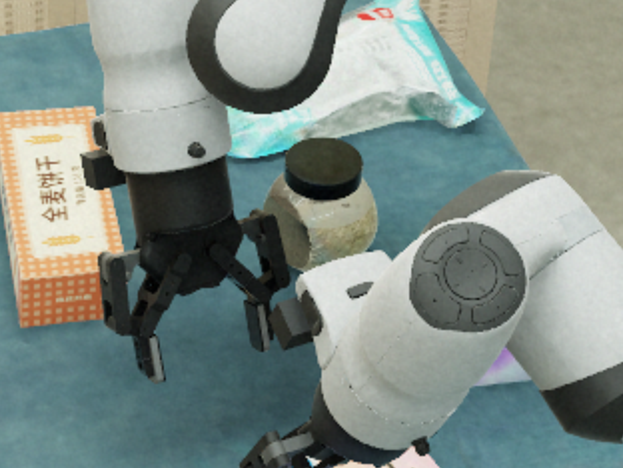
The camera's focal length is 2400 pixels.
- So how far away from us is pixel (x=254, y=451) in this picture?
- about 161 cm
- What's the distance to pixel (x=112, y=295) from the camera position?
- about 175 cm
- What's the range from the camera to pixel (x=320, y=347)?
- about 155 cm
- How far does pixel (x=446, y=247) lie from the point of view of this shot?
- about 142 cm
